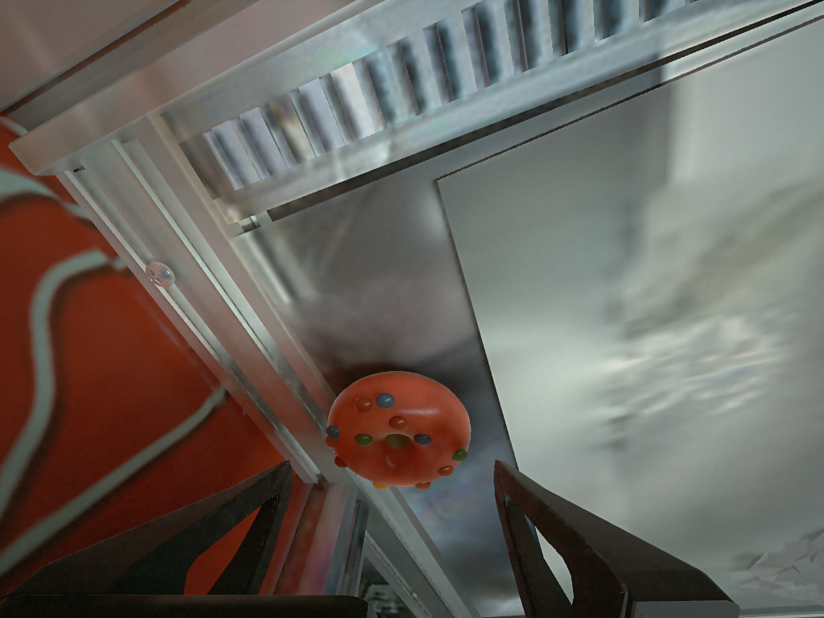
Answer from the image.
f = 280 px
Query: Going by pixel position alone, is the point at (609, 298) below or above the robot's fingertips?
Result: The point at (609, 298) appears above the robot's fingertips in the image.
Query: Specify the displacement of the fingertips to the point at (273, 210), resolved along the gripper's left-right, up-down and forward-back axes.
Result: It's 0.058 m to the left, 0.120 m up and 0.026 m forward.
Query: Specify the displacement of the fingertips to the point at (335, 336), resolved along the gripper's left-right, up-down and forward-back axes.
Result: It's 0.027 m to the left, 0.062 m up and 0.010 m forward.
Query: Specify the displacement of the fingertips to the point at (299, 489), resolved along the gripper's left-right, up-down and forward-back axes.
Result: It's 0.065 m to the left, 0.051 m down and 0.048 m forward.
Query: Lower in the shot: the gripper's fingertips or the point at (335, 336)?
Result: In the shot, the gripper's fingertips appear lower than the point at (335, 336).
